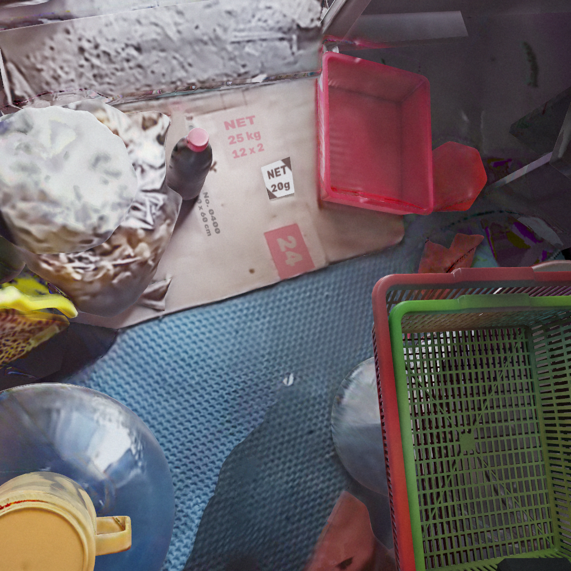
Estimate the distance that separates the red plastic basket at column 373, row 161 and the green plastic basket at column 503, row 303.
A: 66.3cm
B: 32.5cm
A
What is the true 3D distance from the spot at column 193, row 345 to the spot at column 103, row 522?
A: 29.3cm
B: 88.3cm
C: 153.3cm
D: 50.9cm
D
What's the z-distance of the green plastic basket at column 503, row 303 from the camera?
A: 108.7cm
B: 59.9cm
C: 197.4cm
B
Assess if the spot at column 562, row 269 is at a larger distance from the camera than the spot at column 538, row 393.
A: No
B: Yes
B
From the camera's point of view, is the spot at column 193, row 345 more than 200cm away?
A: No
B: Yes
A
